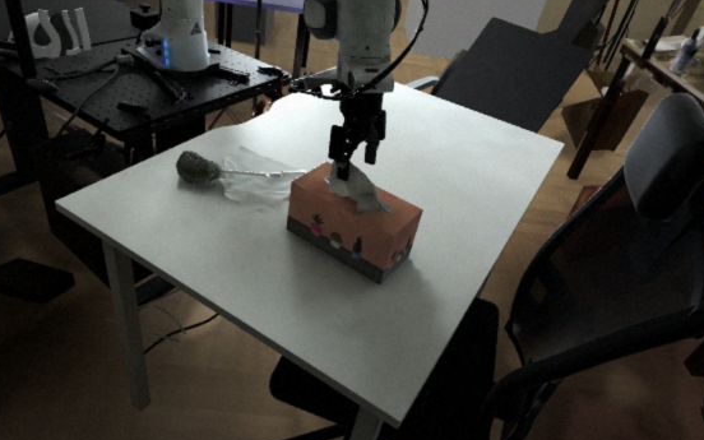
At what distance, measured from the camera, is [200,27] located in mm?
1388

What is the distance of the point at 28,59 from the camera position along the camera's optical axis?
1294 millimetres

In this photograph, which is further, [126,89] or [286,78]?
[286,78]

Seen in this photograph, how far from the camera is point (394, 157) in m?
1.37

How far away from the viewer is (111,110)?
125.5 cm

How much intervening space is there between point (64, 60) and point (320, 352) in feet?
4.06

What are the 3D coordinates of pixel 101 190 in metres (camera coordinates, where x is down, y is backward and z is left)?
(-0.062, -1.049, 0.534)

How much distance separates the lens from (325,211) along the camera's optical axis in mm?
954

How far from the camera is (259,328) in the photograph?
0.83 metres

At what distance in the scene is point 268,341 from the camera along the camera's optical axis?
820mm

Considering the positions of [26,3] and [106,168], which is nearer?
[106,168]

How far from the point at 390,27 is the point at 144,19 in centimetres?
132.5

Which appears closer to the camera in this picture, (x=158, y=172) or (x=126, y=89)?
(x=158, y=172)

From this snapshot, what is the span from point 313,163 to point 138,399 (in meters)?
0.84

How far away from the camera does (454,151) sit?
145.4 cm

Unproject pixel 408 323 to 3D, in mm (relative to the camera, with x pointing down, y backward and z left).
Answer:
(184, -893, -101)

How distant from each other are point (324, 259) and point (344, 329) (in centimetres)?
17.8

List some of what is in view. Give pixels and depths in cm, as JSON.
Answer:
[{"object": "scrubber", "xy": [189, 166], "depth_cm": 109.4}, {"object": "white tissue", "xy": [364, 205], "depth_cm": 92.8}, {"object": "pink tissue box", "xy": [336, 222], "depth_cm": 95.2}]
